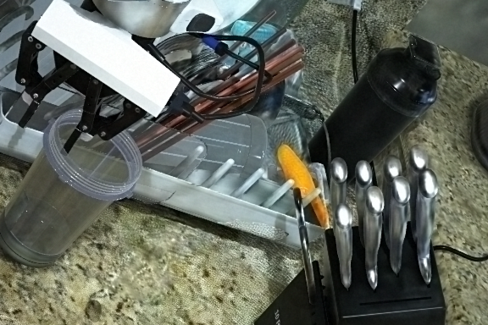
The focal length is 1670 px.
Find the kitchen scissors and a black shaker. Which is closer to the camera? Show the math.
Kitchen scissors: at (307, 261), depth ≈ 165.8 cm
Black shaker: at (359, 134), depth ≈ 202.5 cm
Depths: 165.8 < 202.5
Answer: kitchen scissors
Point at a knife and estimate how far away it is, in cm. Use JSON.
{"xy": [423, 195], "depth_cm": 164.2}
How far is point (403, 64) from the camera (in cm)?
198.4
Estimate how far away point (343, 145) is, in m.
2.041
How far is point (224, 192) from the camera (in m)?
1.876
